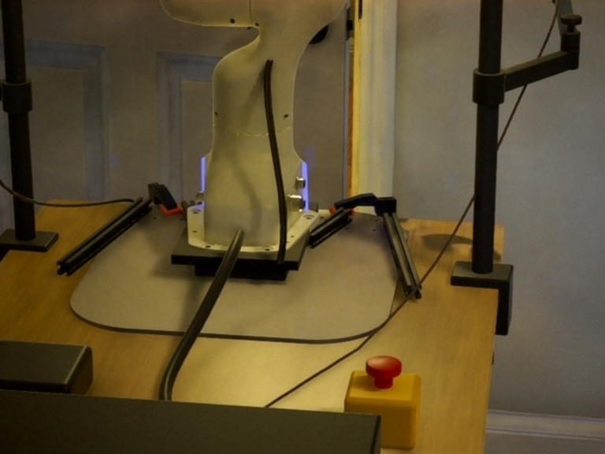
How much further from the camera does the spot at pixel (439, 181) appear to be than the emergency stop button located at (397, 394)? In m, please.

1.43

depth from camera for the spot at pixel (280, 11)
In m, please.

2.52

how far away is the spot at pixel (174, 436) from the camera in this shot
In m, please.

1.95

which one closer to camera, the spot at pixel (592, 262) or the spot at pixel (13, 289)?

spot at pixel (13, 289)

